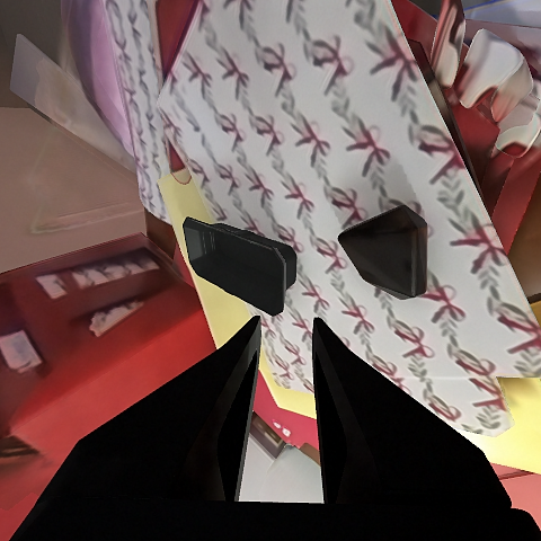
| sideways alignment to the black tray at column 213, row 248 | Left by 6.9 cm. |
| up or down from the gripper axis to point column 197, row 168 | Up. |
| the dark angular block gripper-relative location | Right by 4.8 cm, up by 3.5 cm, forward by 2.4 cm. |
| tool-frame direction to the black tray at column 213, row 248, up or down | Down. |
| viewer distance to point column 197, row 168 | 21.7 cm. |
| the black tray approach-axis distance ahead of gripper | 12.4 cm. |
